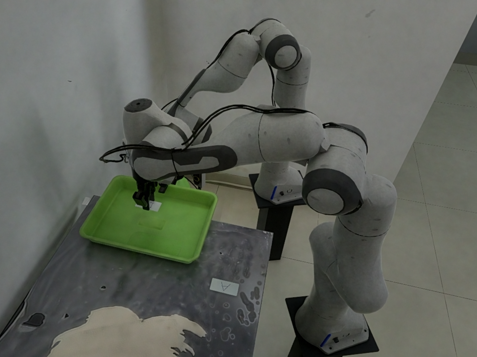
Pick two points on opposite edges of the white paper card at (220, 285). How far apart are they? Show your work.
Actual size: about 7.4 cm
Opposite edges: (211, 283), (238, 290)
Size in pixels = sqrt((238 - 211)^2 + (290 - 283)^2) = 28 px
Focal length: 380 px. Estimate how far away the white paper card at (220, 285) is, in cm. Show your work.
Depth = focal length * actual size / size in pixels = 380 * 7.4 / 28 = 100.4 cm
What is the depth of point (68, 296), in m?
1.000
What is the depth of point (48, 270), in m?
1.059
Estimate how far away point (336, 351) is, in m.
1.143
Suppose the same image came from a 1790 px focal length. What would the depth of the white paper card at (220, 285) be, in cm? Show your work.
Depth = focal length * actual size / size in pixels = 1790 * 7.4 / 28 = 473.1 cm
